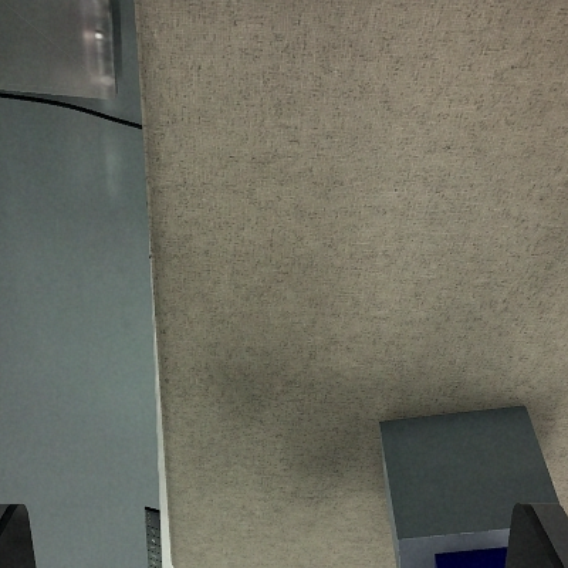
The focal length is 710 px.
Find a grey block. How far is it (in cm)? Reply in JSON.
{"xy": [456, 497], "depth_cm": 38.9}
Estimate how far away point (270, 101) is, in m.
0.285
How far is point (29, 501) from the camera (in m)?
1.902
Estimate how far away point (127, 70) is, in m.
1.071
